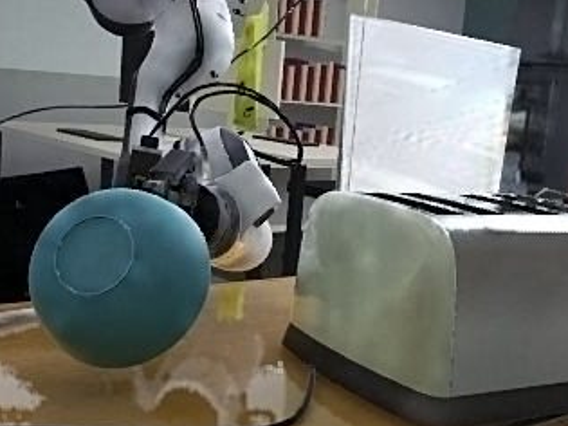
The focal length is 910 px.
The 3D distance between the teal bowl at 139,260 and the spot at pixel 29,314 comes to 10.7 inches.
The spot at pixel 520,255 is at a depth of 31.3 inches.
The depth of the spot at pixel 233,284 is 48.9 inches.
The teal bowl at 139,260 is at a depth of 30.8 inches.
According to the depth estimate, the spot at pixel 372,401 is 31.9 inches from the camera.
